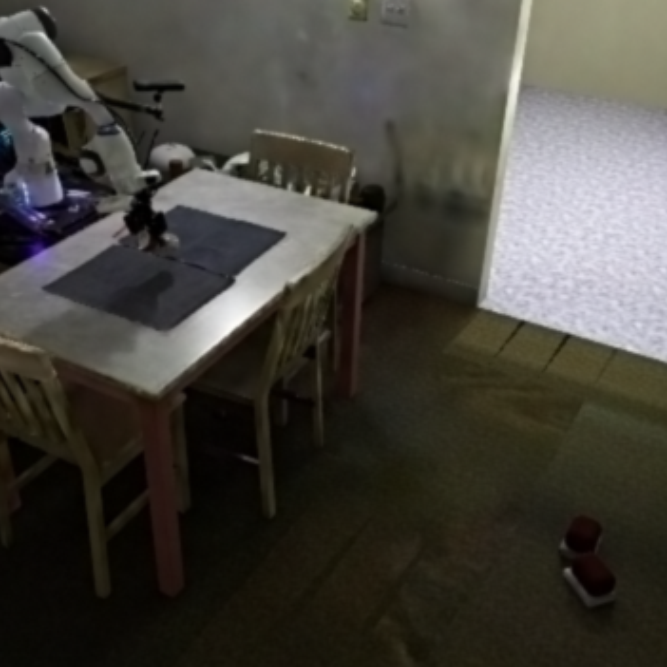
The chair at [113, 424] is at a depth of two hundred thirty-seven centimetres.
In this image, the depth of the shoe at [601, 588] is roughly two hundred forty-four centimetres.
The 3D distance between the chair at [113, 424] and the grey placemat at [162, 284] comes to forty-two centimetres.
